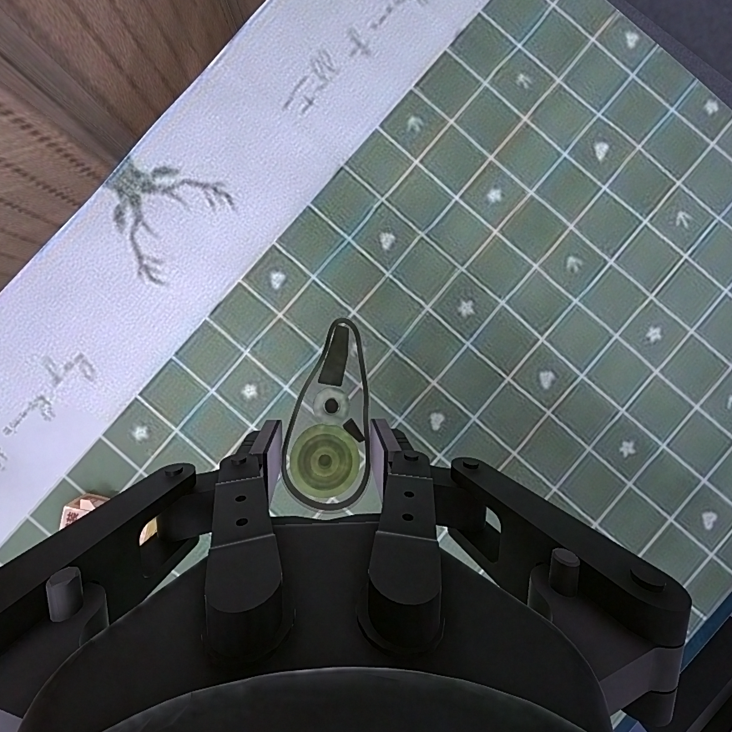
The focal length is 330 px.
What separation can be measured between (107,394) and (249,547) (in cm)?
30.9

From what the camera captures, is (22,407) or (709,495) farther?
(709,495)

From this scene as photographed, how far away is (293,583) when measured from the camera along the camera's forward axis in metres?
0.07

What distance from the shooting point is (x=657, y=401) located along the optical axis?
32.5cm

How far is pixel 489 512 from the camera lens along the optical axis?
31.7 cm

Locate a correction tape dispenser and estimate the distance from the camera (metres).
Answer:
(329, 404), 0.151 metres

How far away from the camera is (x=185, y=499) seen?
9.7 cm

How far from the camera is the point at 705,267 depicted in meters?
0.32

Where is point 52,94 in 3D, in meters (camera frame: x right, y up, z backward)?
(-0.319, 0.275, -0.293)

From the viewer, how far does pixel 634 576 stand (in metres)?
0.07

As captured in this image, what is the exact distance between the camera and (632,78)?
309mm

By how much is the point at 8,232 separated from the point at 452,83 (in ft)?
2.19

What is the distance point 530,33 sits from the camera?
29.9cm

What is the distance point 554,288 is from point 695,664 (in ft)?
1.31

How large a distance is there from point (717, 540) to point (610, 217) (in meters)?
0.31

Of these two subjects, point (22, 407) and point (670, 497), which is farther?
point (670, 497)

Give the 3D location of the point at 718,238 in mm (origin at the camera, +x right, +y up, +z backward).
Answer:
(324, 122, -323)

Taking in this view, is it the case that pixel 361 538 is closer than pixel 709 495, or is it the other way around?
pixel 361 538
